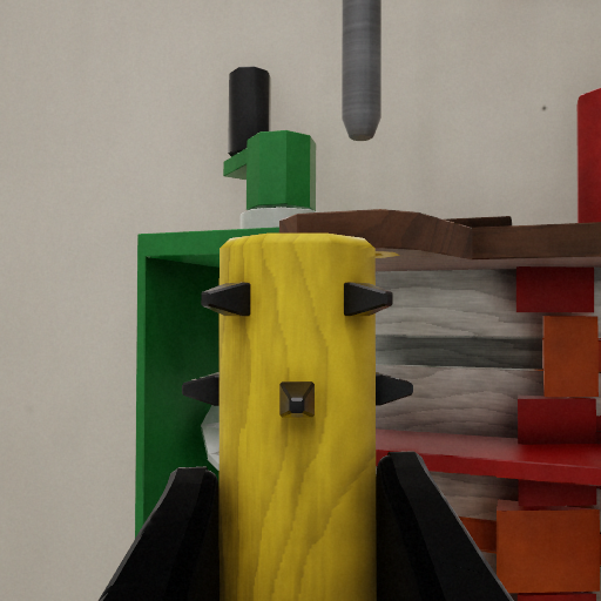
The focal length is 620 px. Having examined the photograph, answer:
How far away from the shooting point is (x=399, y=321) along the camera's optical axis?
17.1 centimetres

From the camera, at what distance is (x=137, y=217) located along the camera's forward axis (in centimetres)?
30.3

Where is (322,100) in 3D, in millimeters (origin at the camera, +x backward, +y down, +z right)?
(-271, -88, 10)

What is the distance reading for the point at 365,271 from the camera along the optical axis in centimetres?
8.6

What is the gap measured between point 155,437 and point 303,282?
12.5cm

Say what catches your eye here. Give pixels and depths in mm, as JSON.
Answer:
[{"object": "crank", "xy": [281, 163], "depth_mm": 199}, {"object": "brown wall", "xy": [411, 237], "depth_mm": 113}, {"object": "orange bar", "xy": [573, 371], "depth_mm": 153}, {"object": "axle", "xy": [367, 27], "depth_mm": 122}, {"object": "drum", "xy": [302, 501], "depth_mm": 80}]

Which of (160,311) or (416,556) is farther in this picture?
(160,311)

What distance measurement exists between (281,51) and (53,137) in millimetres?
131

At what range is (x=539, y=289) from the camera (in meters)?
0.15

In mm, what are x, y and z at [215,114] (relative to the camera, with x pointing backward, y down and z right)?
(-289, -87, -40)

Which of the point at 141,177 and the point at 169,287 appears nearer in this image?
the point at 169,287

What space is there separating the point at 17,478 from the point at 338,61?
26.5 centimetres

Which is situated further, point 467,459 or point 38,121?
point 38,121

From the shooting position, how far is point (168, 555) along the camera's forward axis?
0.229 feet

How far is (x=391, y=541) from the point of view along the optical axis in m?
0.08

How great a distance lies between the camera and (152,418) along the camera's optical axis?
0.19m

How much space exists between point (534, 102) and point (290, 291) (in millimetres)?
201

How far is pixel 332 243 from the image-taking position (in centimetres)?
8.1
